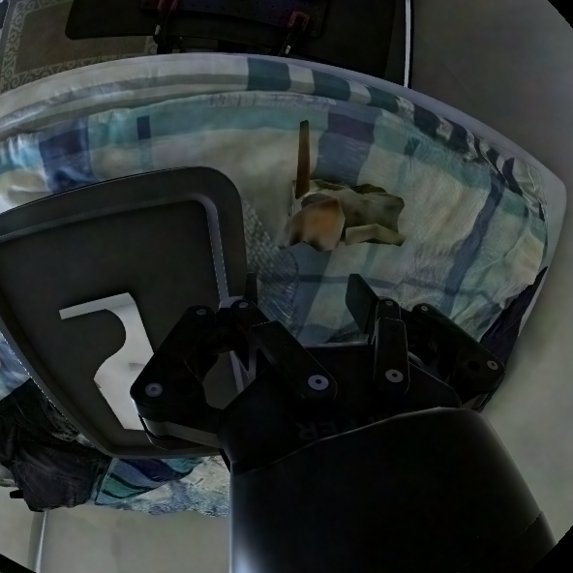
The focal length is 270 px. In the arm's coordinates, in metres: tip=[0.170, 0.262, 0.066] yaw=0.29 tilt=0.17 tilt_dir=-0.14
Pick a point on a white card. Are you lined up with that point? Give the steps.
White card: pixel (112, 385)
Going straight down, the gripper lands at: (261, 218)
Error right in the picture ≈ -0.176 m
Error up in the picture ≈ -0.132 m
Picture right, in the arm's axes = (cos(yaw), sin(yaw)) = (cos(0.29), sin(0.29)) = (0.958, 0.286)
Picture up, in the arm's axes = (-sin(yaw), cos(yaw)) = (-0.286, 0.958)
Move = error right × picture right + error up × picture up = -0.176 × (0.958, 0.286) + (-0.132) × (-0.286, 0.958) = (-0.131, -0.177) m
Goal = tip + move = (0.170, 0.262) + (-0.131, -0.177) = (0.039, 0.085) m
Distance to move = √((-0.131)² + (-0.177)²) = 0.220 m
Lined up (within 0.02 m)? 0.220 ≥ 0.02, so no
